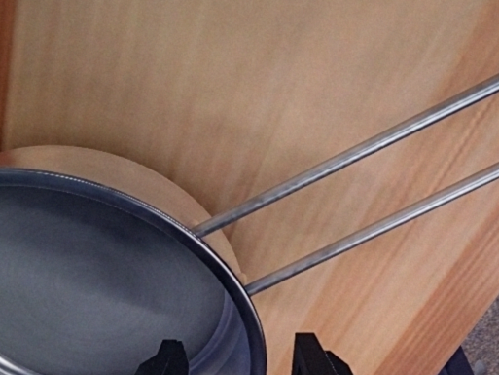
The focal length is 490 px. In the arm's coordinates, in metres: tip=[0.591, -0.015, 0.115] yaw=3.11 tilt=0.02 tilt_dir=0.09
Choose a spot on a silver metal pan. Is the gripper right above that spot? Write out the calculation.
Silver metal pan: at (83, 278)
Going straight down, the gripper lands at: (241, 315)
Gap right in the image ≈ -0.044 m
Gap up in the image ≈ 0.009 m
Image right, in the arm's axes = (cos(yaw), sin(yaw)) = (cos(3.11), sin(3.11)) = (-1.000, 0.032)
Image up, in the arm's axes = (-sin(yaw), cos(yaw)) = (-0.032, -1.000)
Move = gap right × image right + gap up × image up = -0.044 × (-1.000, 0.032) + 0.009 × (-0.032, -1.000) = (0.044, -0.010) m
Target = tip + move = (0.591, -0.015) + (0.044, -0.010) = (0.635, -0.025) m
Length of the move = √(0.044² + (-0.010)²) = 0.045 m
Lined up (within 0.02 m)? 0.045 ≥ 0.02, so no
